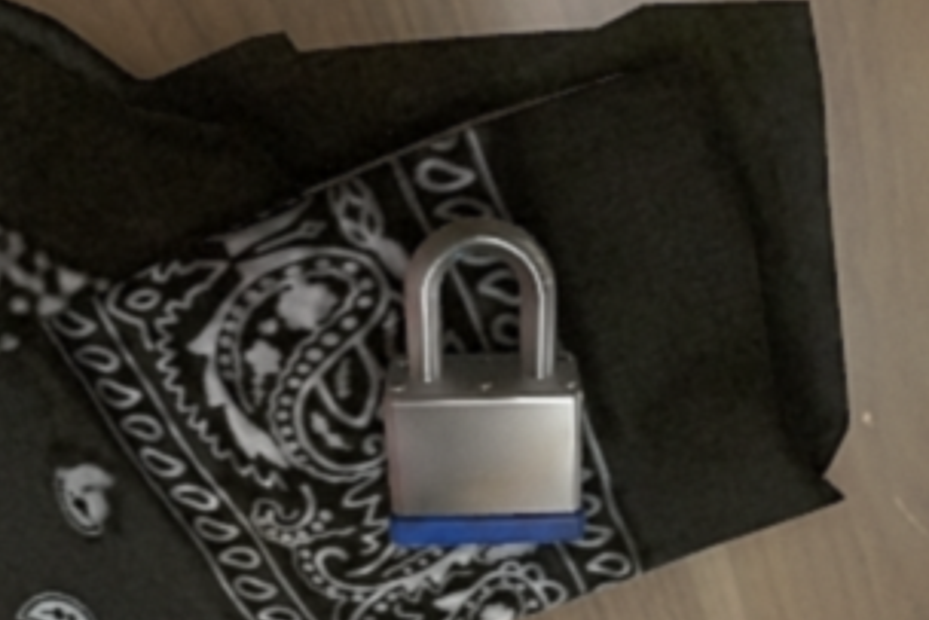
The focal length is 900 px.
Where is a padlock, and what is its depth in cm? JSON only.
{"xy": [502, 481], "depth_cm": 18.2}
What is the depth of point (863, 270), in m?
0.202
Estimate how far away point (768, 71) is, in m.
0.181
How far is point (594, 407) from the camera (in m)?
0.199
